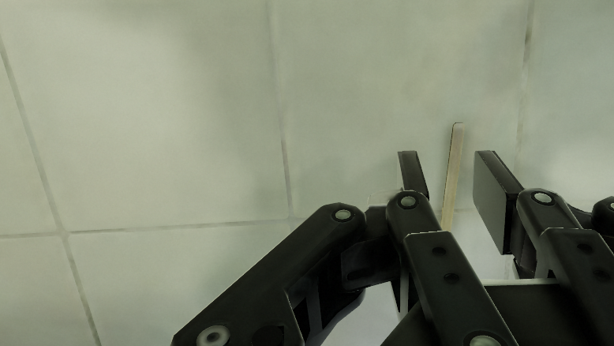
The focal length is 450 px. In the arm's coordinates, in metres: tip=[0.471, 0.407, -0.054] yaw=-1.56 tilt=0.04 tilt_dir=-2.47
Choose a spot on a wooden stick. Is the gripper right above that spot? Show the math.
Wooden stick: at (451, 165)
Spot straight below the gripper: (425, 135)
Offset right in the picture ≈ 0.013 m
Offset up in the picture ≈ -0.014 m
Picture right, in the arm's axes = (cos(yaw), sin(yaw)) = (cos(-1.56), sin(-1.56)) = (0.011, -1.000)
Picture up, in the arm's axes = (-sin(yaw), cos(yaw)) = (1.000, 0.011)
Move = offset right × picture right + offset up × picture up = 0.013 × (0.011, -1.000) + (-0.014) × (1.000, 0.011) = (-0.014, -0.013) m
New position = tip + move = (0.471, 0.407) + (-0.014, -0.013) = (0.457, 0.394) m
Length of the move = √((-0.014)² + (-0.013)²) = 0.019 m
Lined up (within 0.02 m)? 0.019 < 0.02, so yes
